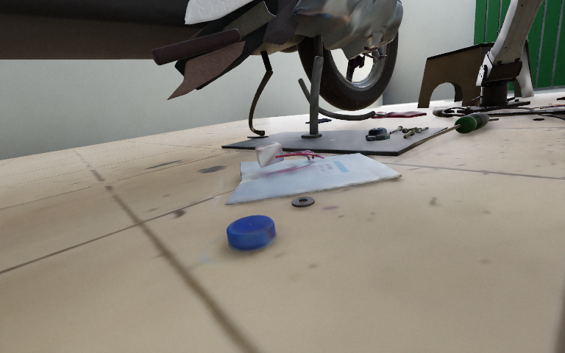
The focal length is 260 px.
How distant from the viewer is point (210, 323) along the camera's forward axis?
127mm

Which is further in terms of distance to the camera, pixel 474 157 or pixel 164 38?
pixel 164 38

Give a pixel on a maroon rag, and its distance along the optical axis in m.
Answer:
(419,113), 0.863 m

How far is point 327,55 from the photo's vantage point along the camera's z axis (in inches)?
29.84

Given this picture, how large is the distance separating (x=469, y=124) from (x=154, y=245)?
0.536 meters

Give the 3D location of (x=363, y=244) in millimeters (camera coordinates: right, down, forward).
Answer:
(55, 46, 176)

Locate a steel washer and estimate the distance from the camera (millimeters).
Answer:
(302,204), 250 millimeters

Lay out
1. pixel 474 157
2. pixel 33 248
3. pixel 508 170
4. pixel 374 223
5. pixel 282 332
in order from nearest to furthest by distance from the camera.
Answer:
pixel 282 332, pixel 374 223, pixel 33 248, pixel 508 170, pixel 474 157

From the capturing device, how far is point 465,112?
2.528 feet

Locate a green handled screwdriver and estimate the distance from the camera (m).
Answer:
[466,125], 0.471 m

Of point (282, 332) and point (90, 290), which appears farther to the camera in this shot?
point (90, 290)

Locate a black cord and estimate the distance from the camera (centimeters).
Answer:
[494, 114], 55.4 centimeters

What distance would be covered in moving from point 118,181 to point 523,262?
0.572 meters

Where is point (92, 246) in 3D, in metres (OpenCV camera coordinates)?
(-0.170, 0.063, 0.230)

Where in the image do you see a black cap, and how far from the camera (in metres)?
[376, 132], 0.500 metres

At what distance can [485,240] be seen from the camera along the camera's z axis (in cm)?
16.1

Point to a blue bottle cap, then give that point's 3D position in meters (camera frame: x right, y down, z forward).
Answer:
(243, 236), at (-0.028, 0.043, 0.183)

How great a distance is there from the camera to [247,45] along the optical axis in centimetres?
47.7

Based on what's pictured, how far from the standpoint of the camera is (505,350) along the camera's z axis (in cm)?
9.6

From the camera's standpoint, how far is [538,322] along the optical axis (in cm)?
10.5

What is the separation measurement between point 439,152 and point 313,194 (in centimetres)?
22.8

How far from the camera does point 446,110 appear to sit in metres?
0.719

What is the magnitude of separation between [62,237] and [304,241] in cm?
25.1
